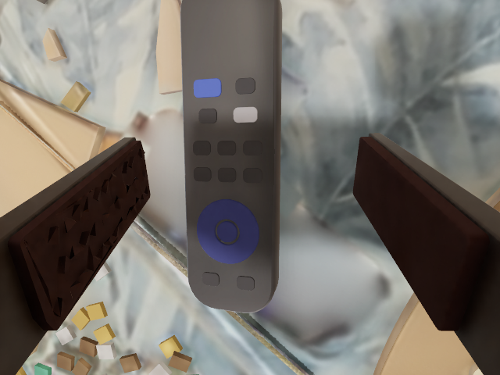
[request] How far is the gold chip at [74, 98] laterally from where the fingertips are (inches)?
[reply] Left: 3.8 inches
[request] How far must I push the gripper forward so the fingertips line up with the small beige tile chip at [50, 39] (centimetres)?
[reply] 8.8 centimetres
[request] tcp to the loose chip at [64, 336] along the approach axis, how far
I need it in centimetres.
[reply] 4.1 centimetres
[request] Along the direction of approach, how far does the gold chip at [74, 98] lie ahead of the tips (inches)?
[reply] 3.1 inches
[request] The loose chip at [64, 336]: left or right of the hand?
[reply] Left
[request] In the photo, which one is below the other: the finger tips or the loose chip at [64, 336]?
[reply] The loose chip at [64, 336]
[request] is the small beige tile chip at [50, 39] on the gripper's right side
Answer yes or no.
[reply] No
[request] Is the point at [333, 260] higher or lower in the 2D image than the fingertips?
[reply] Lower
